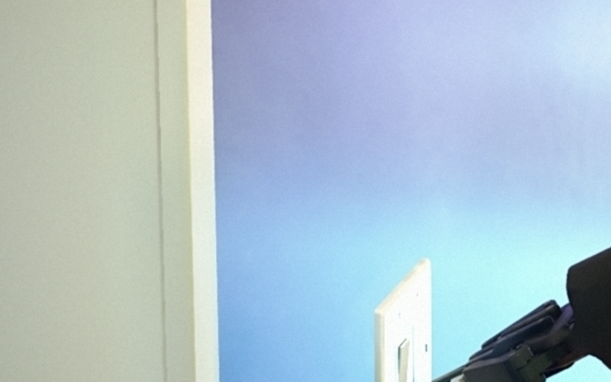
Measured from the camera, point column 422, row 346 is 2.4 metres away.
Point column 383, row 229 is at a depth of 2.3 metres.
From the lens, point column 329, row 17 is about 2.2 metres away.
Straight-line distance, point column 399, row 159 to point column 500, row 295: 0.3 metres.
